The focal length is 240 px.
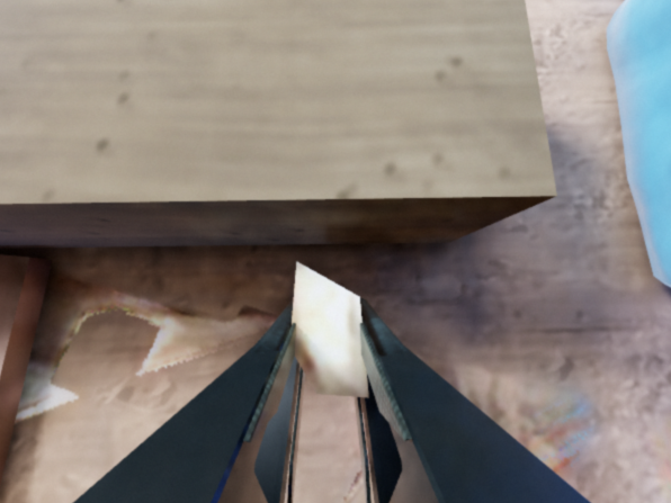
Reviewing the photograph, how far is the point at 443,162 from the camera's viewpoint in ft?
0.22

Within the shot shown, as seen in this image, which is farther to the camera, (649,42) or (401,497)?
(649,42)

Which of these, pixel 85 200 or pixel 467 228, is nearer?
pixel 85 200

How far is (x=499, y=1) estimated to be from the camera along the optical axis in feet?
0.25

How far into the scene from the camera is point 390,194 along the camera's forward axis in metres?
0.07

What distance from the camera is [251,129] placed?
6.8 cm

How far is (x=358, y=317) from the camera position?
0.249ft

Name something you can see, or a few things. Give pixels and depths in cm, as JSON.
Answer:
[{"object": "small offcut", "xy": [336, 343], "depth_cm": 7.4}]

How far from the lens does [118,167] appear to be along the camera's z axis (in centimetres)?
6.6

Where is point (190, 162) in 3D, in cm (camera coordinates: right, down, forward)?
(-4.1, -2.5, 6.6)

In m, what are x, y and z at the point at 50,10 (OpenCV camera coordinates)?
(-0.094, -0.080, 0.075)

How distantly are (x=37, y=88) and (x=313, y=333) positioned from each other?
0.11m

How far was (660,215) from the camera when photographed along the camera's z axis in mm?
114

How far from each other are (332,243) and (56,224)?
0.351ft

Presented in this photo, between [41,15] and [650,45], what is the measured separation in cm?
26.0

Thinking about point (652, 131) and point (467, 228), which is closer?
point (467, 228)

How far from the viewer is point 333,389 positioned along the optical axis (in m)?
0.07

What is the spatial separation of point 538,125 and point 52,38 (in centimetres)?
15.3
